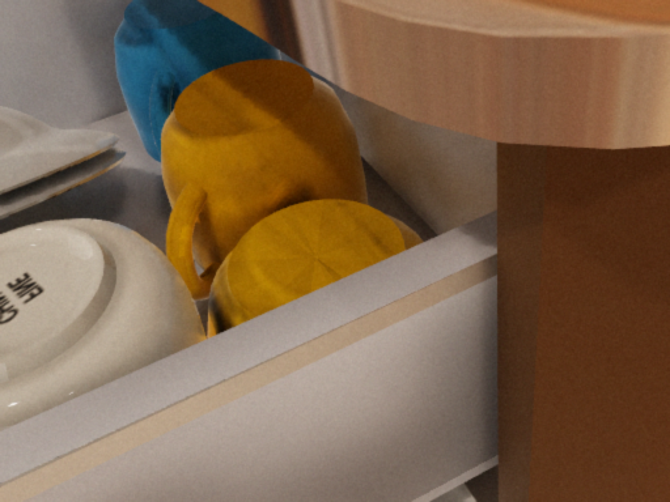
The spot at (300, 184) and the white plate at pixel (35, 161): which is further from the camera? Reply in plain English. Answer: The spot at (300, 184), I'd say.
The spot at (411, 122) and the spot at (507, 226): which is further from the camera? Reply in plain English. Answer: The spot at (411, 122), I'd say.
The spot at (491, 256) and the spot at (538, 203): which is further from the camera? Reply in plain English. Answer: The spot at (491, 256), I'd say.
